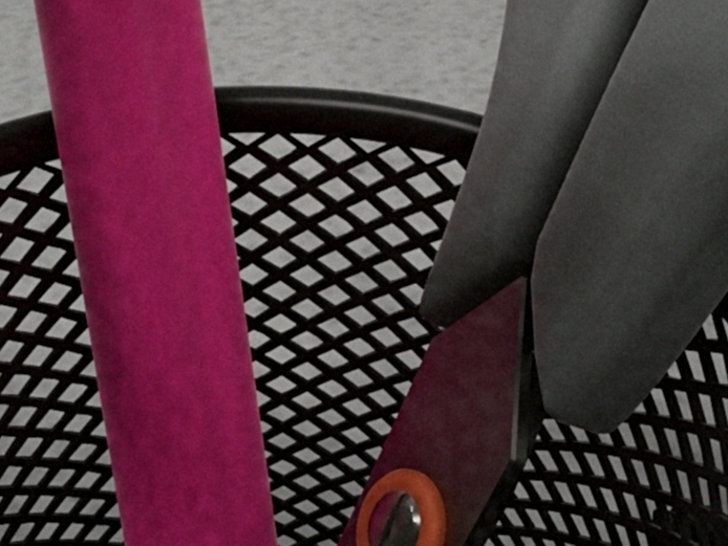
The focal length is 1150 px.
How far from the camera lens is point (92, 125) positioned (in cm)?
10.3

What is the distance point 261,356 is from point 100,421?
0.021m

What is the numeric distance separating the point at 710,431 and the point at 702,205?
0.026 metres

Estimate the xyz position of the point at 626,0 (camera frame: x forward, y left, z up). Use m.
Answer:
(0.099, -0.022, 0.023)

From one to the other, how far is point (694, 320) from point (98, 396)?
203mm

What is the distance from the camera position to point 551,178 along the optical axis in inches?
3.92

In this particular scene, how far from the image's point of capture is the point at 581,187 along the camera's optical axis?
9.3 cm

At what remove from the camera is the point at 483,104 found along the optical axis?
0.384m

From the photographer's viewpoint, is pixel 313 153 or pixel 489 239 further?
pixel 313 153

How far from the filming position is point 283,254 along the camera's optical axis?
318mm

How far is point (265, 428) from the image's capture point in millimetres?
265

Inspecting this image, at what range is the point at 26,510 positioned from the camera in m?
0.138

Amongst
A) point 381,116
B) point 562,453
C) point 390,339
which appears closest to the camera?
point 381,116

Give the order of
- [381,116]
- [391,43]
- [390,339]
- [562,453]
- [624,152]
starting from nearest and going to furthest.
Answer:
1. [624,152]
2. [381,116]
3. [562,453]
4. [390,339]
5. [391,43]

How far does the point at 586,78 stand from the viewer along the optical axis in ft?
0.324

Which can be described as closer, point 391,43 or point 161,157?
point 161,157

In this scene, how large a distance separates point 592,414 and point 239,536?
1.53 inches

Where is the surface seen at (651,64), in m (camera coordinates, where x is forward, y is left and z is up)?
(0.091, -0.023, 0.016)

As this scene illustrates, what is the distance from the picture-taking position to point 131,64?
10.2 cm

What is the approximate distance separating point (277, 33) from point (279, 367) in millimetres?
301

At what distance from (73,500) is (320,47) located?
0.219 meters

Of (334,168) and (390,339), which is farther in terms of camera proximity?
(390,339)

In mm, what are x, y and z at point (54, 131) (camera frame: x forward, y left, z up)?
(116, 32, 14)
